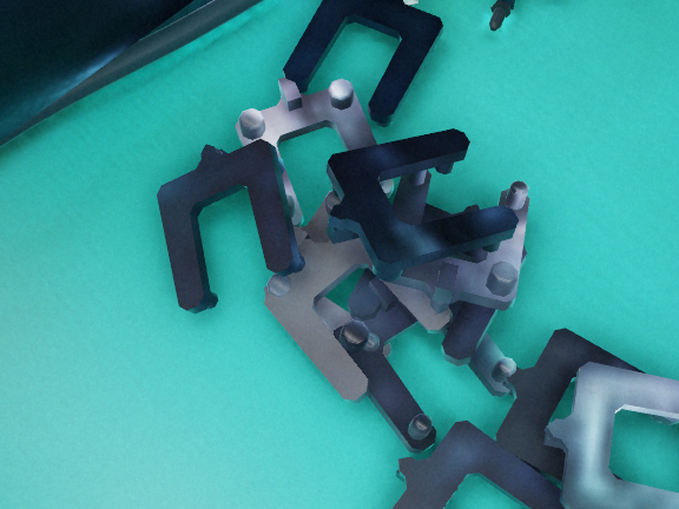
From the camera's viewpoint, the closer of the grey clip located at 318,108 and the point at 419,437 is the point at 419,437.
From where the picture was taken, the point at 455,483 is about 15.9 cm away.
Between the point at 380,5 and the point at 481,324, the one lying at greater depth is the point at 380,5.
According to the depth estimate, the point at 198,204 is 17.7 cm from the camera.
